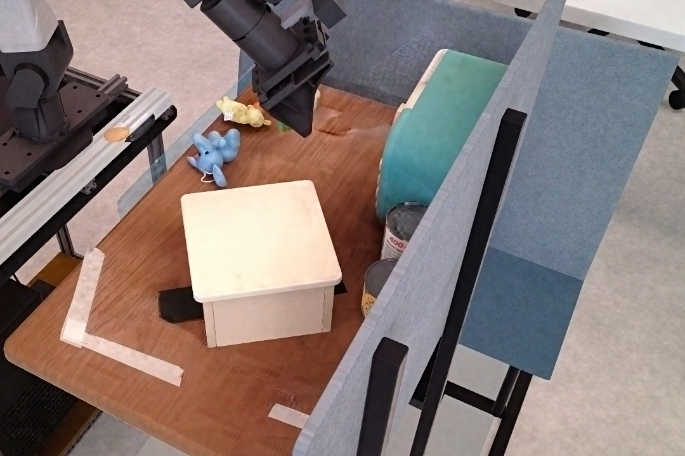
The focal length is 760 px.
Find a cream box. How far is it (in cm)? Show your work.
Pixel: (271, 238)
Opposite edges: (237, 188), (258, 341)
Apparent span = √((258 − 237)² + (341 − 188)²) = 154 px
Physical span ≈ 16.8 cm
Distance = focal length × physical span / apparent span = 760 × 16.8 / 154 = 82.9 cm
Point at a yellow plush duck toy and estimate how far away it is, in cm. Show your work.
Pixel: (252, 112)
Opposite edges: (217, 107), (263, 115)
Apparent span = √((263 − 217)² + (115 − 107)²) = 47 px
Physical span ≈ 6.8 cm
Distance = focal length × physical span / apparent span = 760 × 6.8 / 47 = 110.0 cm
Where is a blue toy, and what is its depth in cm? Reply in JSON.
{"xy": [211, 147], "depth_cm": 99.1}
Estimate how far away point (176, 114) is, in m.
1.138
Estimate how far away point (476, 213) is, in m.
0.815
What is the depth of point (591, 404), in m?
1.520
